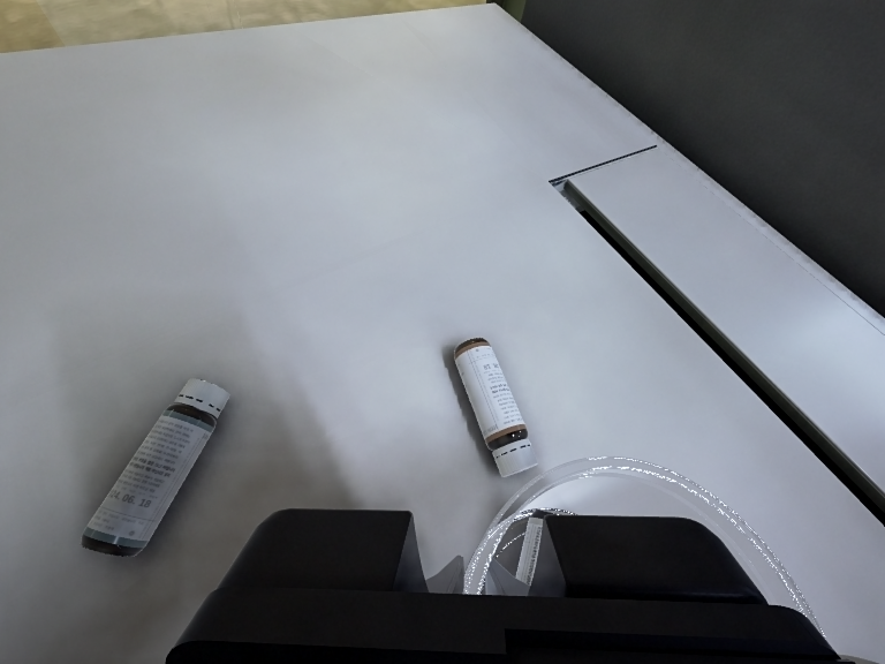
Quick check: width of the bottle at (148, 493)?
Best guess: 2.4 centimeters.
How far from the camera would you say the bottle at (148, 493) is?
I'd estimate 16.4 centimeters.
